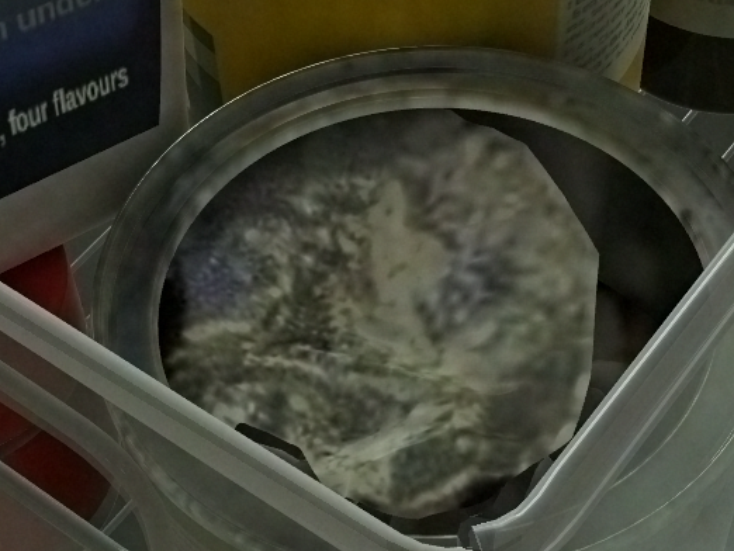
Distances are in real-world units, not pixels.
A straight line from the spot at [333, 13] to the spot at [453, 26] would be 0.7 in long.
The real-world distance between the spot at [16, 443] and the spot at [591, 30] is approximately 4.0 in.
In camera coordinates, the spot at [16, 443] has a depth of 9.0 in.
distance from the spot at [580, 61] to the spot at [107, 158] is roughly 2.9 in
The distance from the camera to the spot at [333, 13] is 9.2 in.
